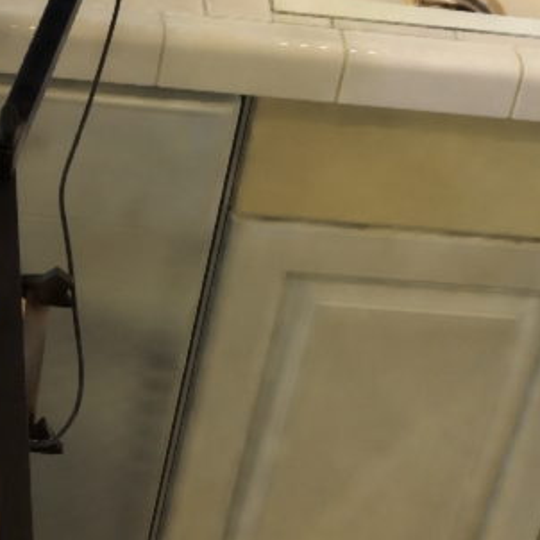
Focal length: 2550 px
How far apart, point to point, are the base cabinet door at (378, 469) and the spot at pixel (506, 335), in m? Digits only.
0.22
How far apart, point to point, are the spot at pixel (505, 438) and the spot at pixel (227, 25), in m? Digits only.
0.60
How far apart, point to point, are the spot at pixel (438, 251) and the spot at pixel (303, 388), in m? Digits only.
0.21
How far apart, point to point, are the spot at pixel (224, 215) and the spot at pixel (333, 156), in m? Digits only.
0.13
Range to the spot at pixel (506, 335), in m? Digits only.
2.47
Guess how far the spot at pixel (303, 388) is from the lens. I need it in m. Digits only.
2.50
If I'm looking through this camera, how far away is the base cabinet door at (378, 469), in m? Digits only.
2.58
depth check: the spot at pixel (227, 25) beyond the spot at pixel (505, 438)? Reply YES or NO.
NO
